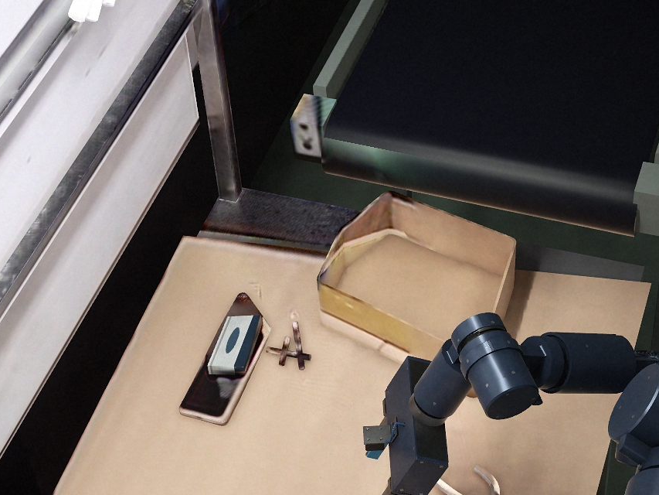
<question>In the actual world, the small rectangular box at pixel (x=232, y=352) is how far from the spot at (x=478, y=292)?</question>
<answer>0.39 m</answer>
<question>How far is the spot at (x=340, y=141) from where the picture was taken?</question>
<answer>2.25 m</answer>
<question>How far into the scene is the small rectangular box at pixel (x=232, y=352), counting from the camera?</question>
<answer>2.32 m</answer>
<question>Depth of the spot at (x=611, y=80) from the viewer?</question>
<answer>2.28 m</answer>
